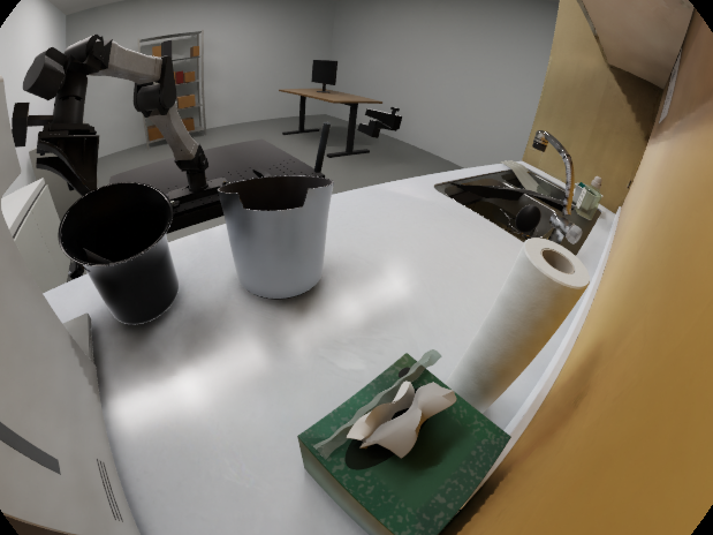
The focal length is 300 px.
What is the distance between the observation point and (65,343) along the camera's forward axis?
8.25 inches

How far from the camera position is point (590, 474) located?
75 millimetres

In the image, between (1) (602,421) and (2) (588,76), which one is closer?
(1) (602,421)

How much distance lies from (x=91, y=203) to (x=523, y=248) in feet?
1.769

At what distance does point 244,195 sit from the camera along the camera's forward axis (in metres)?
0.441

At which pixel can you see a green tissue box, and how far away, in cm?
[409, 485], 15.6 cm

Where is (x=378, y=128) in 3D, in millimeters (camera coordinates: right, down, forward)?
(78, -492, 968)

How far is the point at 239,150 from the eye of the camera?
1.204 metres

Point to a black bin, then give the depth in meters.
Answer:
(149, 272), 0.322 meters

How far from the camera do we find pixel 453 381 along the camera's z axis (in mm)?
300

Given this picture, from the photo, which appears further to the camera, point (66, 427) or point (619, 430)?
point (66, 427)

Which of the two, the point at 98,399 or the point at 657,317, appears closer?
the point at 657,317

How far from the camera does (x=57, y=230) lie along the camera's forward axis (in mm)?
1282

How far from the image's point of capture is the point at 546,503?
87 millimetres

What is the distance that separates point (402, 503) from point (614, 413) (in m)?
0.137

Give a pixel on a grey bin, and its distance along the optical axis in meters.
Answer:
(287, 257), 0.380 meters

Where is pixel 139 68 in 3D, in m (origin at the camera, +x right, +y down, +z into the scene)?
(-0.433, -0.399, 0.383)

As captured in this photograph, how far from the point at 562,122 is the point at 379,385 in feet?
5.273

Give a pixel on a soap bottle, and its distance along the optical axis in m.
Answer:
(589, 205), 0.887 m

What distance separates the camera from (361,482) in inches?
6.14

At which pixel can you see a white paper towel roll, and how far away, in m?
(521, 300), 0.200 m

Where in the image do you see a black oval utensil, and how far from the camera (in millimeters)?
(532, 220), 731 millimeters

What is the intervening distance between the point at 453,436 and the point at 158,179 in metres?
1.209
